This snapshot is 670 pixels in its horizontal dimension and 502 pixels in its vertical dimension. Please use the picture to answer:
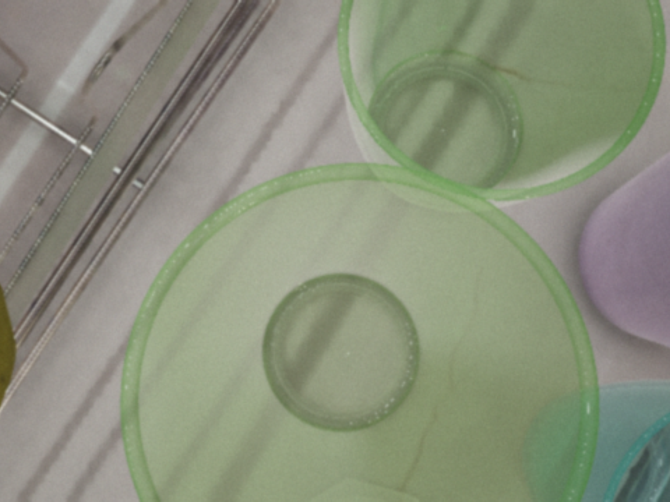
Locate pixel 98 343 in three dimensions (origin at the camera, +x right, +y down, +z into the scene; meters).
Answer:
(-0.091, 0.036, 0.253)

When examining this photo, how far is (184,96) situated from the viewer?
0.574 ft

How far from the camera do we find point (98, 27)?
26.4cm

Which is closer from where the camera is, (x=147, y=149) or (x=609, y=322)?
(x=147, y=149)

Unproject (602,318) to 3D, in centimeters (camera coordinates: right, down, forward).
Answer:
(10.2, 2.6, 25.7)

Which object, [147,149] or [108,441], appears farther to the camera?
[108,441]

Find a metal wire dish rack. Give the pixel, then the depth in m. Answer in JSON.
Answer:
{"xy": [176, 105], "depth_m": 0.174}

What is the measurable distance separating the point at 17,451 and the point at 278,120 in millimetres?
161

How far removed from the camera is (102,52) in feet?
0.864

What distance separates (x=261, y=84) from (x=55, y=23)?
0.285 feet

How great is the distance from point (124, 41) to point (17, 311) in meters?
0.072

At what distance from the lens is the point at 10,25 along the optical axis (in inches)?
10.38

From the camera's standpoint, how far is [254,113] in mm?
262

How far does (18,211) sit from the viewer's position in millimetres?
257

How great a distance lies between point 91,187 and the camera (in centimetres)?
15.0

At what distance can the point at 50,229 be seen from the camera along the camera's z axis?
142mm

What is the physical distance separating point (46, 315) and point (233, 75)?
0.119 metres
